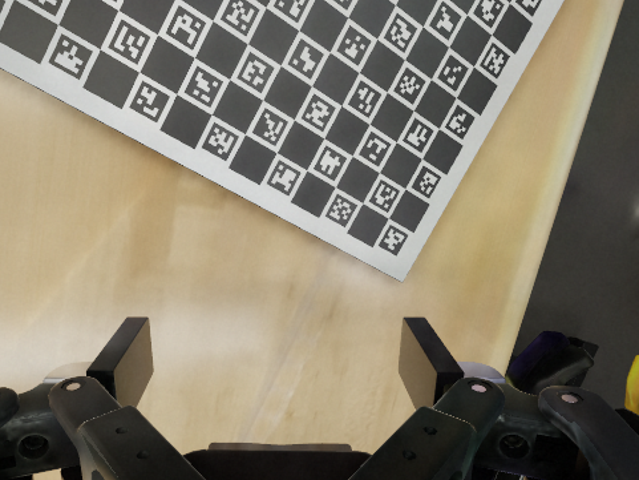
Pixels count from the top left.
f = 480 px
point (339, 278) camera depth: 30.2 centimetres
point (351, 314) camera range: 31.0 centimetres
nearer of point (308, 419) and point (302, 470): Point (302, 470)
point (88, 294) depth from viewpoint: 25.3 centimetres
point (460, 263) camera range: 33.0 centimetres
point (356, 79) range from camera: 27.1 centimetres
